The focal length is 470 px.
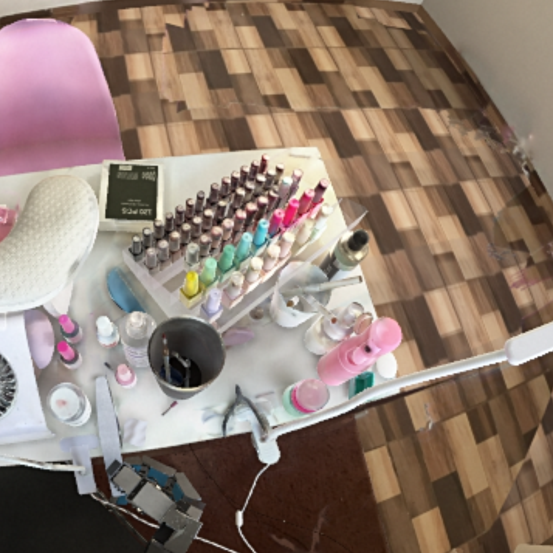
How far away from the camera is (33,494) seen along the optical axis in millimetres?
863

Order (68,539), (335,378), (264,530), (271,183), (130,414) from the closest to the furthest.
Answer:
(130,414)
(335,378)
(271,183)
(68,539)
(264,530)

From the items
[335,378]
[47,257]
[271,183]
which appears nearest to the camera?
[47,257]

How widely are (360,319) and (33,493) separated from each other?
0.822 m

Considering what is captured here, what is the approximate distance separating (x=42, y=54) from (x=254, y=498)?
1.361 meters

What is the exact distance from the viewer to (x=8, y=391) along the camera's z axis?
0.548 m

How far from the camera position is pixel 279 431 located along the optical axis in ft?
1.968

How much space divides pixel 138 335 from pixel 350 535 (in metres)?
1.174

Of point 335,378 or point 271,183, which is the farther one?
point 271,183

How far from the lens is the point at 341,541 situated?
1.324 m

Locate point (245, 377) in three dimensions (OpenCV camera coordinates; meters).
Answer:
(-0.047, 0.154, 0.703)

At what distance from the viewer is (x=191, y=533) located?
50.3cm

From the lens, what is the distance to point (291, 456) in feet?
4.603

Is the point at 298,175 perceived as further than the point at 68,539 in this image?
No

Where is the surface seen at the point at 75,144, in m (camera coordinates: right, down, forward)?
(-0.537, -0.347, 1.129)

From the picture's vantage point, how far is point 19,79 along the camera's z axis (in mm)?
947

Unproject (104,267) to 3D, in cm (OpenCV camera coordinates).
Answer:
(-27.6, -1.3, 71.4)

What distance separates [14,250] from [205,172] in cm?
38.5

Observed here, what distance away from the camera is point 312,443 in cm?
143.4

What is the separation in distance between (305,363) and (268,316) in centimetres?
9.6

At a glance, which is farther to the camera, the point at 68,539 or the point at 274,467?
the point at 274,467

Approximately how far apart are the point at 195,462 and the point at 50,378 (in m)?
0.818

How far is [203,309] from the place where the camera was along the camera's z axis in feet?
1.900
